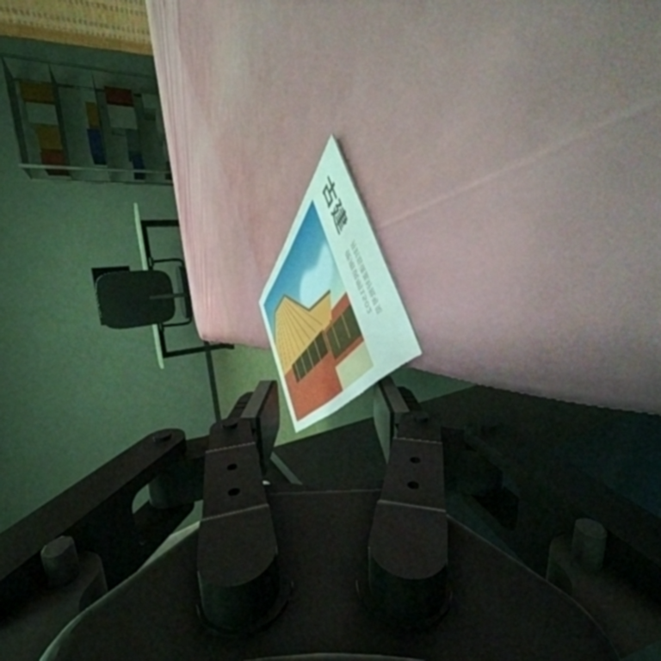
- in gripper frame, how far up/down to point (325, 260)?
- It's 0.058 m up.
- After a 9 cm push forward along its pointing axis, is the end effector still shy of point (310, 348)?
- No.
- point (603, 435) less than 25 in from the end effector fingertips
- Yes.
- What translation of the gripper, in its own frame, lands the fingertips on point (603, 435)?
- You'd move 0.221 m right, 0.083 m down and 0.118 m forward.
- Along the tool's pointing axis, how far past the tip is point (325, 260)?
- Estimated 0.020 m.
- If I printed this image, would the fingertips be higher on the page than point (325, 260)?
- No.
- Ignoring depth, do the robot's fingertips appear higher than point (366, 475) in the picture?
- Yes.
